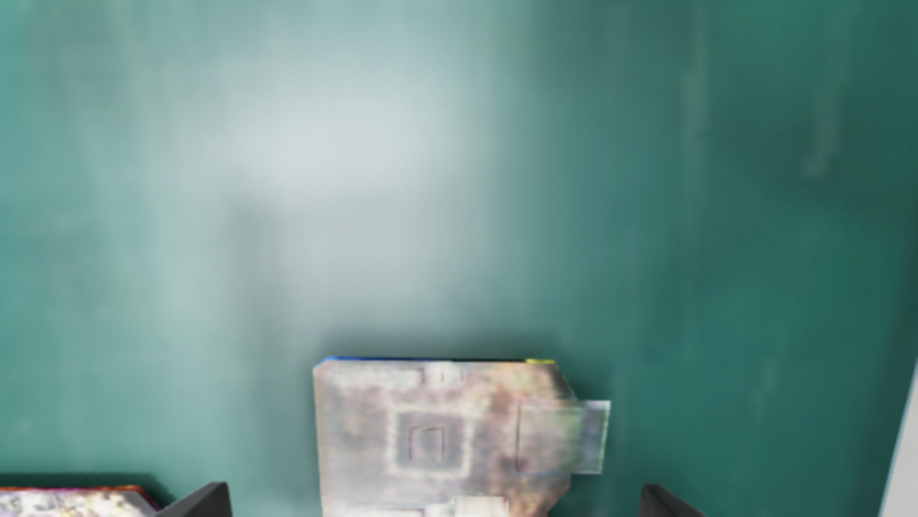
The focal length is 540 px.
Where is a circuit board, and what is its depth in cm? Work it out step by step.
Location: (471, 460)
Endpoints: (317, 435), (604, 439)
Size in pixels = sqrt((604 - 317)^2 + (439 - 435)^2) = 287 px
Physical size ≈ 6.1 cm
Distance from the camera = focal length * physical size / size in pixels = 540 * 6.1 / 287 = 11.5 cm
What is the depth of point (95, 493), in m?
0.121
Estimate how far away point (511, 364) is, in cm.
11.1
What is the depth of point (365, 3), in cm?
9.5
